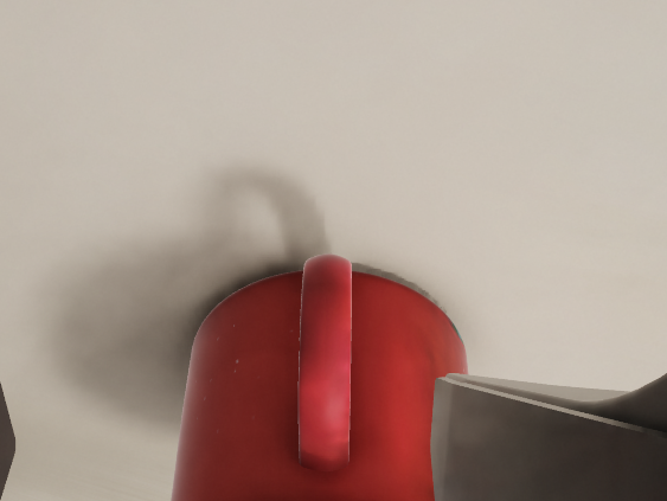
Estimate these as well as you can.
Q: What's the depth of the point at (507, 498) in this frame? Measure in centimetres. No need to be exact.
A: The depth is 8 centimetres.
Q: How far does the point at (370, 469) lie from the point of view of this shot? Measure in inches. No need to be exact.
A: Close to 10 inches.
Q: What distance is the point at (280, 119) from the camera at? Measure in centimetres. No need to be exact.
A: Around 26 centimetres.
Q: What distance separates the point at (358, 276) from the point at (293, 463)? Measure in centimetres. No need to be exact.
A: Straight line: 6 centimetres.
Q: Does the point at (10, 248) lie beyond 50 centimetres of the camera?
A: No.
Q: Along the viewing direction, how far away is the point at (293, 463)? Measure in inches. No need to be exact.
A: The point at (293, 463) sits about 10 inches away.
